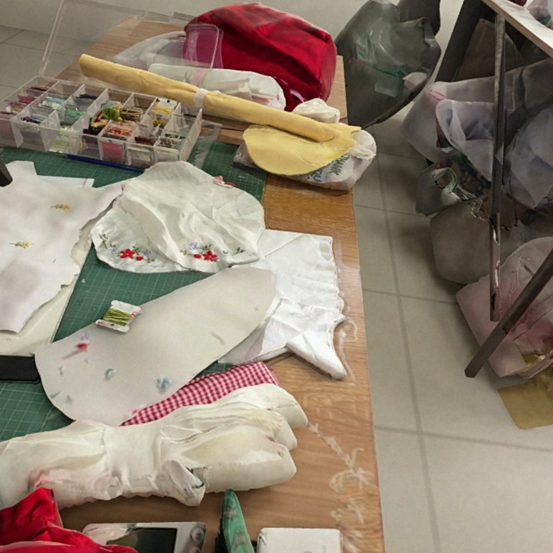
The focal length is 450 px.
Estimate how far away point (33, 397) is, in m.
0.428
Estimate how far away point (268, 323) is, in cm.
52.7
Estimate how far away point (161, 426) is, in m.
0.376
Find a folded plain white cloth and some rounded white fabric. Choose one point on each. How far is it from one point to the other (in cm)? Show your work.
Folded plain white cloth: pixel (295, 316), depth ≈ 54.6 cm
Rounded white fabric: pixel (166, 218), depth ≈ 63.5 cm
Difference in the image plane ≈ 22.7 cm
Depth difference = 63.5 - 54.6 = 8.9 cm
Straight-line distance = √(difference in the image plane² + depth difference²) = √(22.7² + 8.9²) = 24.4 cm
